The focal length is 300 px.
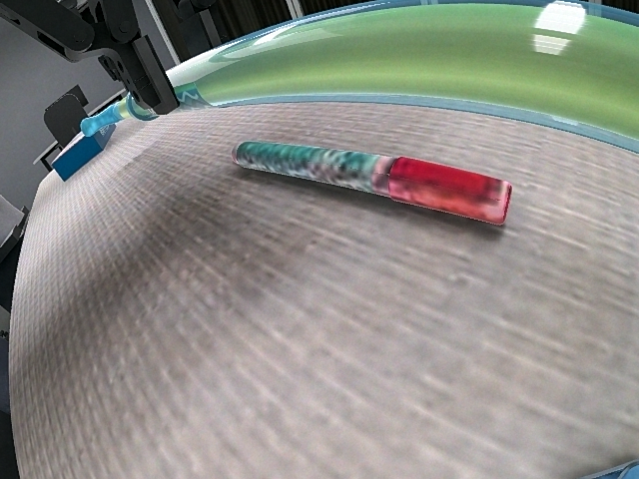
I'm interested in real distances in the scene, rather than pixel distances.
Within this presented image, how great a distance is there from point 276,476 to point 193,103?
13.3 cm

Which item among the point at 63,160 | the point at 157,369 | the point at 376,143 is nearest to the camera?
the point at 157,369

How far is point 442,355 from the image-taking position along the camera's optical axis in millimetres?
72

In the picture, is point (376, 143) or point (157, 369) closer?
point (157, 369)

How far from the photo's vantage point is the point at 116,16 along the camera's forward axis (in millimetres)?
75

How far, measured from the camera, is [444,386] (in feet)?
0.22

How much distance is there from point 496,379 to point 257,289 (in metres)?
0.08

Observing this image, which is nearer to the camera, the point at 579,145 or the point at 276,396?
the point at 276,396

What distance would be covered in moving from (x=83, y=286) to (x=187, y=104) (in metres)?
0.13

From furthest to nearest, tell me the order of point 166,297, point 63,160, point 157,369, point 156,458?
1. point 63,160
2. point 166,297
3. point 157,369
4. point 156,458

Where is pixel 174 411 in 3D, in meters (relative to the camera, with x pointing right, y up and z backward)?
(-0.048, -0.056, -0.080)

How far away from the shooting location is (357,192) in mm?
128

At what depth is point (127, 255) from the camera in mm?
151

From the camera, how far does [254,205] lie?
5.65 inches

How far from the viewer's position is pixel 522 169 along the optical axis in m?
0.11

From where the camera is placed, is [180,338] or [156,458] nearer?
[156,458]

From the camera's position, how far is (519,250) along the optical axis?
0.08 meters

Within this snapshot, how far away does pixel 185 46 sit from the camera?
1.02m

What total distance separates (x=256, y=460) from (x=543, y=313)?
0.09 metres

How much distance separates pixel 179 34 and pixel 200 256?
4.378 ft

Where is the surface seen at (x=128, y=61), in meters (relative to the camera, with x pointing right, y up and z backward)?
(-0.079, 0.073, -0.091)

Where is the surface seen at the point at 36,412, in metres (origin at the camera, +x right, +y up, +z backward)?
(-0.147, -0.090, -0.088)

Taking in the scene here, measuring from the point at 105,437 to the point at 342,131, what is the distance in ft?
0.63
